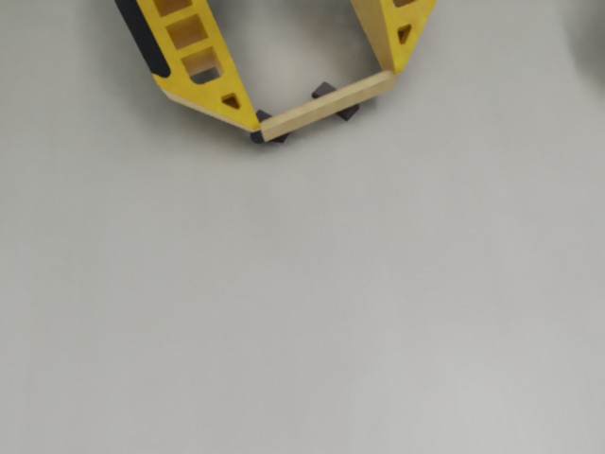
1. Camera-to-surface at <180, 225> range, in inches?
about 8.8 inches
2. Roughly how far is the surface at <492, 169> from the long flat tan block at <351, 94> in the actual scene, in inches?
about 2.4 inches
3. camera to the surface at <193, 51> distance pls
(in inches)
about 7.6 inches
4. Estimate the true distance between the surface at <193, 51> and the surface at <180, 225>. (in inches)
about 2.5 inches
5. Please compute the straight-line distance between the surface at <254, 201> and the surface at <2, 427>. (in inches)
about 4.4 inches
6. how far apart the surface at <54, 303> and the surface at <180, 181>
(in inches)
about 2.4 inches
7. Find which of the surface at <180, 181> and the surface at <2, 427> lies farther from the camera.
the surface at <180, 181>
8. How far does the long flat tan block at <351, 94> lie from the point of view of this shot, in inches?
about 8.5 inches
